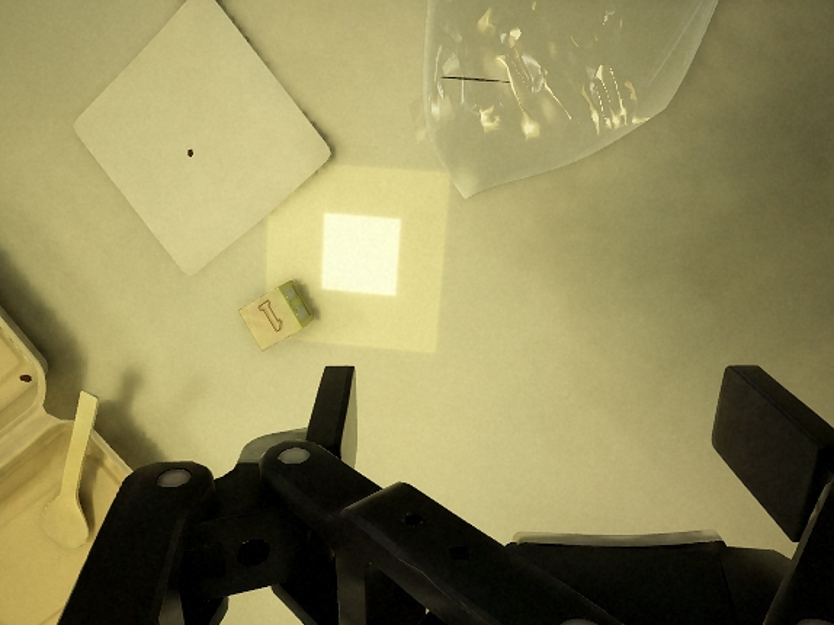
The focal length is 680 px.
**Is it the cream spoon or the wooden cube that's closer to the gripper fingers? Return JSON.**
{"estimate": "wooden cube"}

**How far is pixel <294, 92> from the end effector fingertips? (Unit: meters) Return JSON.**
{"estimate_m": 0.302}

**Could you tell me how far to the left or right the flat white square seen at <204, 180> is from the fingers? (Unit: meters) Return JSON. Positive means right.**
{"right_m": -0.154}

